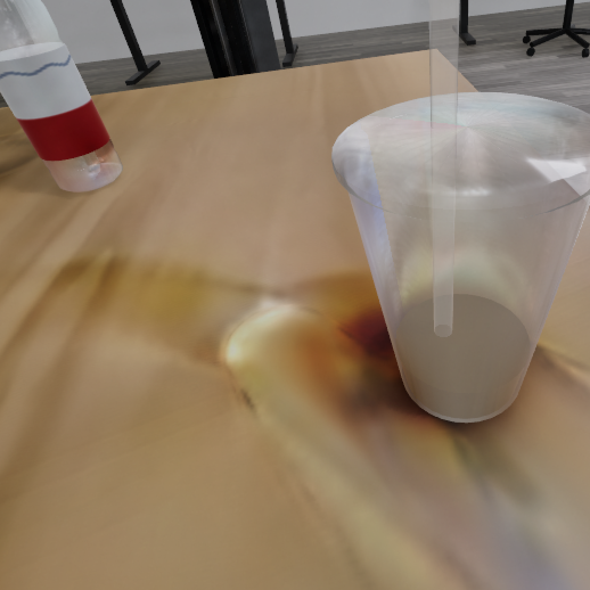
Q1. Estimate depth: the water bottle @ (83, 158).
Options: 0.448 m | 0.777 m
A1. 0.448 m

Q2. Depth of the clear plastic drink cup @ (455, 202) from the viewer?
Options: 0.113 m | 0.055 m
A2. 0.113 m

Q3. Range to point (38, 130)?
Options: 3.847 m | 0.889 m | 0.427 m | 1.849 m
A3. 0.427 m

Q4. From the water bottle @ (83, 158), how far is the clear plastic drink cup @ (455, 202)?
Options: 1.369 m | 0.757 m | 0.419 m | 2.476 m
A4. 0.419 m

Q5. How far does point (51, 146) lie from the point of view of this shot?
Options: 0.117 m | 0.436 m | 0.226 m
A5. 0.436 m

